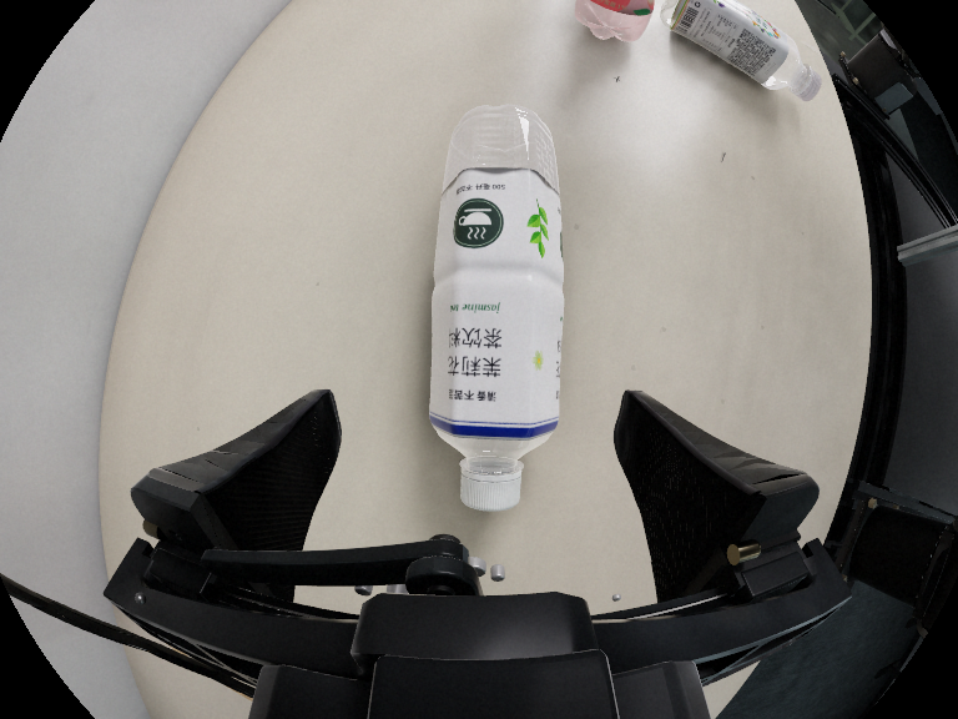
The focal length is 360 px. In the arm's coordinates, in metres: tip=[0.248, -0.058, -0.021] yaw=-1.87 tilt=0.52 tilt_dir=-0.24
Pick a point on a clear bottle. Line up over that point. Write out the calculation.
Clear bottle: pixel (483, 406)
Where the gripper would land: (480, 405)
Error right in the picture ~ 0.001 m
Error up in the picture ~ -0.001 m
Picture right, in the arm's axes = (cos(yaw), sin(yaw)) = (cos(-1.87), sin(-1.87)) = (-0.295, -0.956)
Picture up, in the arm's axes = (-sin(yaw), cos(yaw)) = (0.956, -0.295)
Move = error right * picture right + error up * picture up = 0.001 * (-0.295, -0.956) + (-0.001) * (0.956, -0.295) = (-0.001, -0.001) m
New position = tip + move = (0.248, -0.058) + (-0.001, -0.001) = (0.247, -0.059) m
Length of the move = sqrt((-0.001)**2 + (-0.001)**2) = 0.001 m
Lined up to begin with (within 0.02 m)? 0.001 < 0.02, so yes
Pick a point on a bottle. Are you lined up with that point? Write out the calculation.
Bottle: pixel (729, 33)
Where the gripper would land: (480, 405)
Error right in the picture ~ 0.230 m
Error up in the picture ~ 0.319 m
Picture right, in the arm's axes = (cos(yaw), sin(yaw)) = (cos(-1.87), sin(-1.87)) = (-0.295, -0.956)
Picture up, in the arm's axes = (-sin(yaw), cos(yaw)) = (0.956, -0.295)
Move = error right * picture right + error up * picture up = 0.230 * (-0.295, -0.956) + 0.319 * (0.956, -0.295) = (0.237, -0.314) m
New position = tip + move = (0.248, -0.058) + (0.237, -0.314) = (0.485, -0.372) m
Length of the move = sqrt(0.237**2 + (-0.314)**2) = 0.393 m
Lined up (within 0.02 m)? 0.393 >= 0.02, so no
